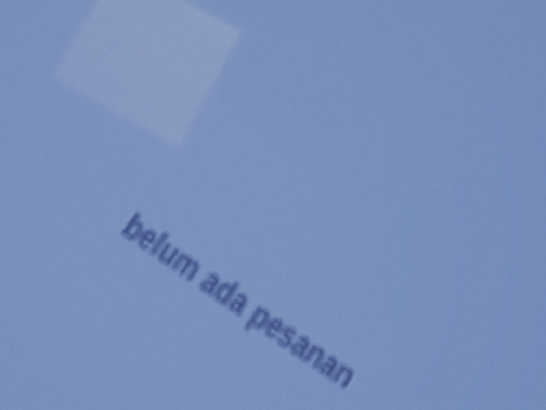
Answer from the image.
Where along the depth axis is the surface at (335, 106), counting from the camera (centimetres)?
9.8 cm

From this vantage point, how far off is the surface at (85, 7) (centimetres)?
9.5 cm

Would the surface at (488, 60) be more than 5 cm from the camera in this shot?
Yes

what is distance between the surface at (36, 72) and the surface at (85, 7)
In centimetres, please.
0.8 cm

What's the camera depth reading for the surface at (163, 222) (centimetres)?
9.1 cm

What depth does the camera see the surface at (419, 367) at (centimetres)?
9.4 cm

